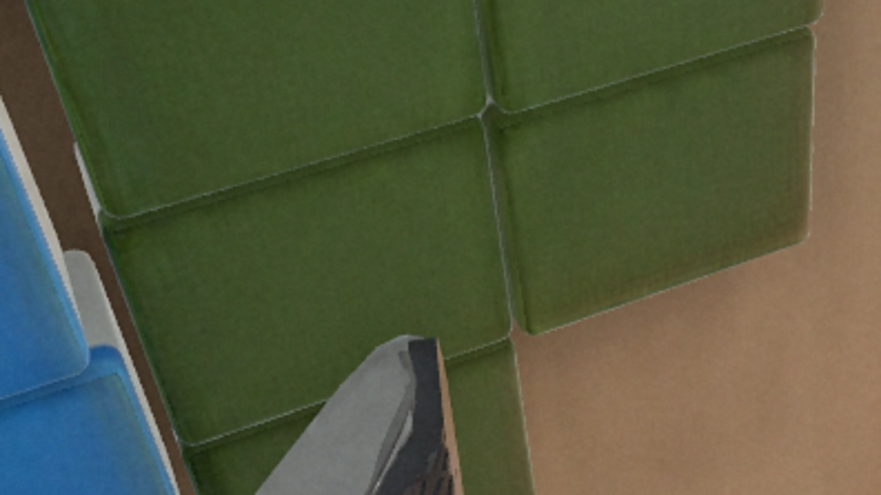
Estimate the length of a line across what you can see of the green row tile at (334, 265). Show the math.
True size ~ 3.6 cm
Endpoints: (124, 296), (501, 242)
Size in the image = sqrt((501 - 124)**2 + (296 - 242)**2) = 381 px
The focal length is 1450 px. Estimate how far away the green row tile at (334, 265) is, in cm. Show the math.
Distance = focal length * true size / size in the image = 1450 * 3.6 / 381 = 13.7 cm
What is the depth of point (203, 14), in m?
0.12
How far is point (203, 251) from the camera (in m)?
0.13
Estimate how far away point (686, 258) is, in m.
0.16
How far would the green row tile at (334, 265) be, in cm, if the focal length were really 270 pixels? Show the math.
Distance = focal length * true size / size in the image = 270 * 3.6 / 381 = 2.6 cm
